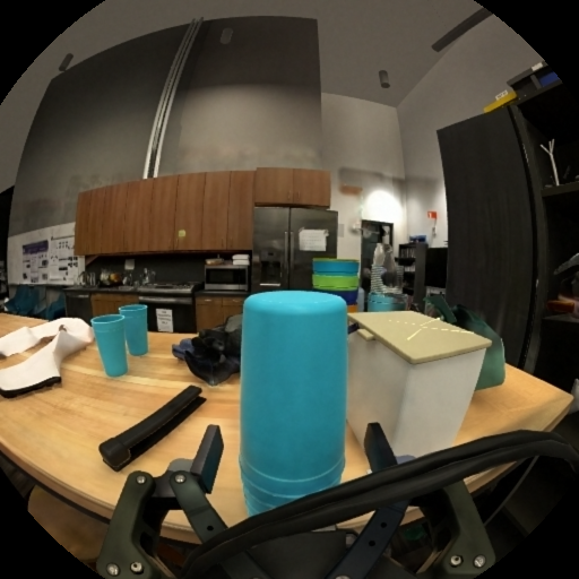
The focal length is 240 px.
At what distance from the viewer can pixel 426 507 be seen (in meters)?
0.066

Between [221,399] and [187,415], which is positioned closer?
[187,415]

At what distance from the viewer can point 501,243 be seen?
593 mm

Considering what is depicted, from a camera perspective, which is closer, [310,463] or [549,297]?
[310,463]

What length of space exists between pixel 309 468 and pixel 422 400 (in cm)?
12.4

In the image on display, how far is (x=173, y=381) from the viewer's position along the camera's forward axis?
0.389m

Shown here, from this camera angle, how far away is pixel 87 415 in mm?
230

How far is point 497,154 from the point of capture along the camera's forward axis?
0.533 metres

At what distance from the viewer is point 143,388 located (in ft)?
1.137

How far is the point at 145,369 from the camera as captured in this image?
16.59 inches

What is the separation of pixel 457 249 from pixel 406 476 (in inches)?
40.14

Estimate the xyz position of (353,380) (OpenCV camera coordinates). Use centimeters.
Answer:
(8.4, 12.0, 28.8)

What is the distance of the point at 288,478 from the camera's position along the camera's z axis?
102 mm

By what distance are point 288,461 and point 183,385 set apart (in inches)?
13.89

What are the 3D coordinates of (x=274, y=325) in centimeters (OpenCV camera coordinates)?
(-0.7, 1.5, 10.0)

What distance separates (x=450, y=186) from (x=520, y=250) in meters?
0.411

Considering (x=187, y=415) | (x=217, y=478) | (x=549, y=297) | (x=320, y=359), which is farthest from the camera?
(x=549, y=297)
